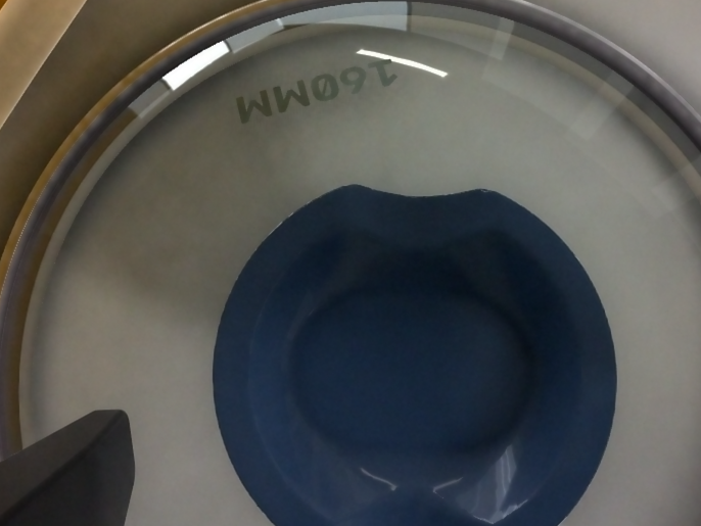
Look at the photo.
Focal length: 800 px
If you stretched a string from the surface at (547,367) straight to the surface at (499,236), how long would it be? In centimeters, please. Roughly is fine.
Best guess: 2 cm.
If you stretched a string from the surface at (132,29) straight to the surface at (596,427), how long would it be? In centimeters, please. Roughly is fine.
Best guess: 14 cm.
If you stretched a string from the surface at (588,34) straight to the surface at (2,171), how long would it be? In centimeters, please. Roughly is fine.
Best guess: 14 cm.
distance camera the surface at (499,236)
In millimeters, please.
124 mm from the camera.
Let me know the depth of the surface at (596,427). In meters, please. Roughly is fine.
It's about 0.12 m away.
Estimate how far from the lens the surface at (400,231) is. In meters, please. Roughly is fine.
0.13 m, roughly.
